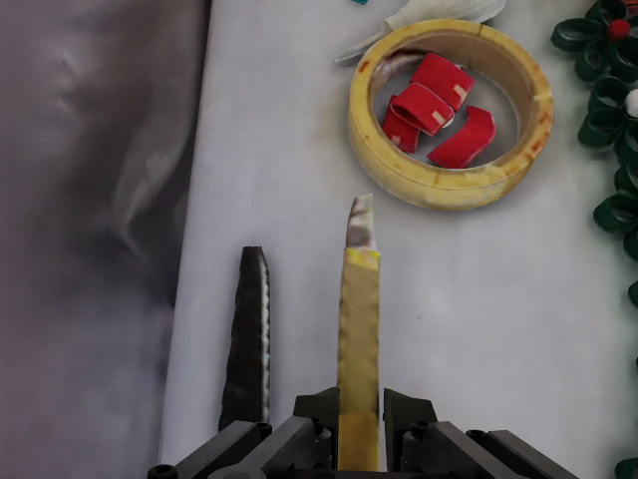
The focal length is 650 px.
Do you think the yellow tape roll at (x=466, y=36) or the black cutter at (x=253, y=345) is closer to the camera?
The black cutter.
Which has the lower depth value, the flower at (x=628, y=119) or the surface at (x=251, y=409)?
The surface at (x=251, y=409).
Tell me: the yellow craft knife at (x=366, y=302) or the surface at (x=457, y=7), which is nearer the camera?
The yellow craft knife at (x=366, y=302).
